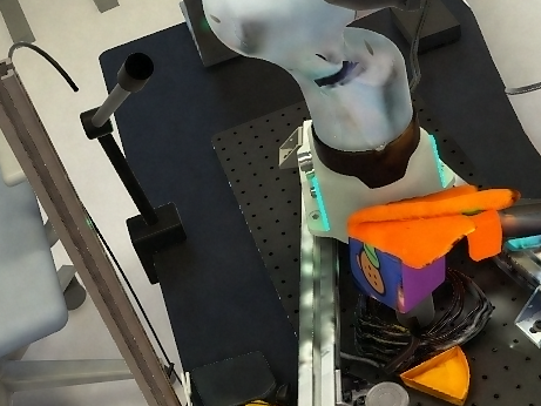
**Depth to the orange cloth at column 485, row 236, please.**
1.00 m

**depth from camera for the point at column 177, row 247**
1.24 m

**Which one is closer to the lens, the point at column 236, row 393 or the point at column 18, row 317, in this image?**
the point at column 236, row 393

